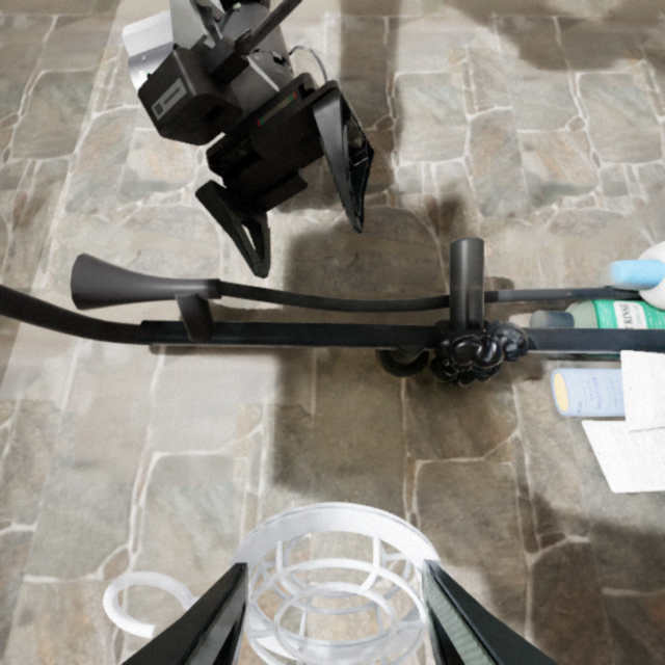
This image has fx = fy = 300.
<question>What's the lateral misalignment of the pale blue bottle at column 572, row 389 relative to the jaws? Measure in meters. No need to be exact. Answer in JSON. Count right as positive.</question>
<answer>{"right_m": 0.27}</answer>
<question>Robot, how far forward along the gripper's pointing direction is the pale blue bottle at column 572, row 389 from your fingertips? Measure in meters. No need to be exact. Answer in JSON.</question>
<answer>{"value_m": 0.22}</answer>
